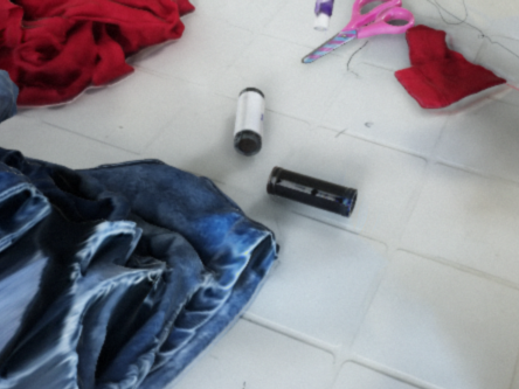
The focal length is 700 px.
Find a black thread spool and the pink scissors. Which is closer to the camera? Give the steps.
Black thread spool: pixel (302, 192), depth ≈ 45.3 cm
Pink scissors: pixel (391, 9), depth ≈ 63.2 cm
Comparison: 45.3 < 63.2
Closer: black thread spool
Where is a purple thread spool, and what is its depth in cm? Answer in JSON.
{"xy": [324, 18], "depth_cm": 49.7}
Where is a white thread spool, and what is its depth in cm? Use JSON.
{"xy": [254, 124], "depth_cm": 49.3}
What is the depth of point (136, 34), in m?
0.567
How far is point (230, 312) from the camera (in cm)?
39.1
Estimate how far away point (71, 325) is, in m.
0.309
